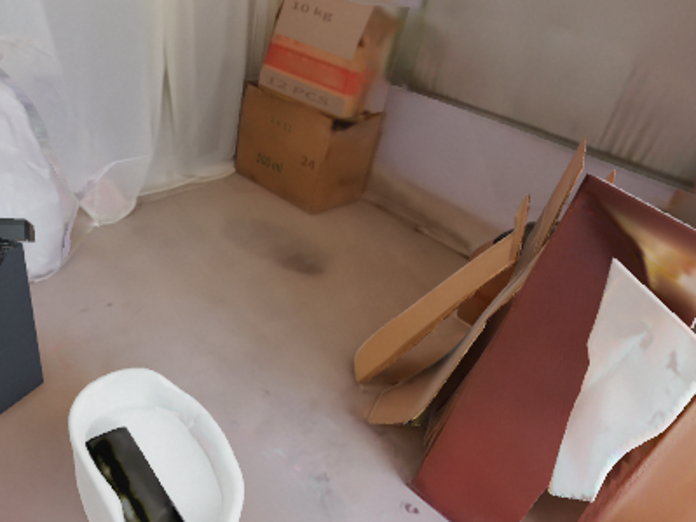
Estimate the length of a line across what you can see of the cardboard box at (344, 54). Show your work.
Physical span ≈ 55.6 cm
Opposite edges: (265, 33), (393, 67)
Span in pixels = √((393 - 265)² + (67 - 33)²) = 132 px
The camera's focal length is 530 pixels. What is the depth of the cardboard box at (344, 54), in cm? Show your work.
Depth = focal length · physical span / span in pixels = 530 · 55.6 / 132 = 223.2 cm
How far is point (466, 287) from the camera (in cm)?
127.5
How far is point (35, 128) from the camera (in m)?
1.60
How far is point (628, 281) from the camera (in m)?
0.76
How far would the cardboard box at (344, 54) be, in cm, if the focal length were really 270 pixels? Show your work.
Depth = focal length · physical span / span in pixels = 270 · 55.6 / 132 = 113.7 cm
